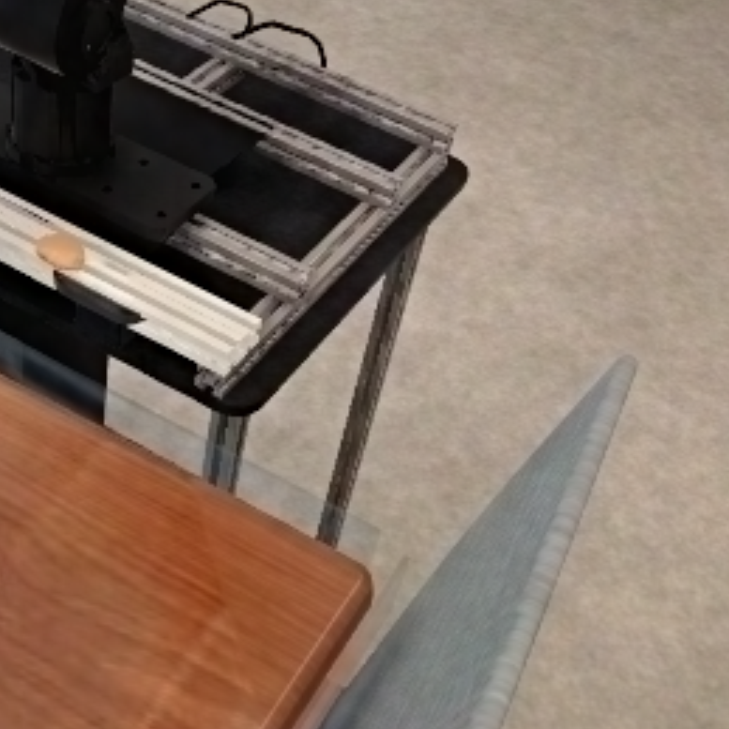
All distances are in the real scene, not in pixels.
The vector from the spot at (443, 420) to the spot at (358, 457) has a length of fifty-five centimetres.
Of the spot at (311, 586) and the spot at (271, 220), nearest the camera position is the spot at (311, 586).
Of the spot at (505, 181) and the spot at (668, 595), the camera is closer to the spot at (668, 595).
